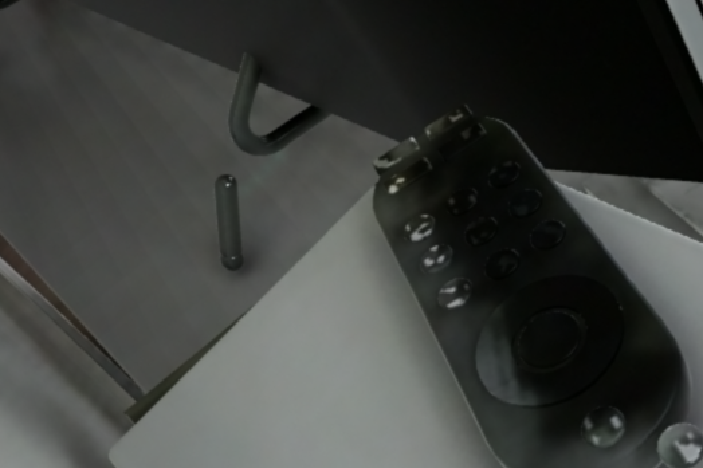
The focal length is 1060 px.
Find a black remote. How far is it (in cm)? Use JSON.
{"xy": [599, 409], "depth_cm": 17.9}
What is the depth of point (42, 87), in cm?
80.3
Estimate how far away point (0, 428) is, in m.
0.232
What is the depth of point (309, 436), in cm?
22.6
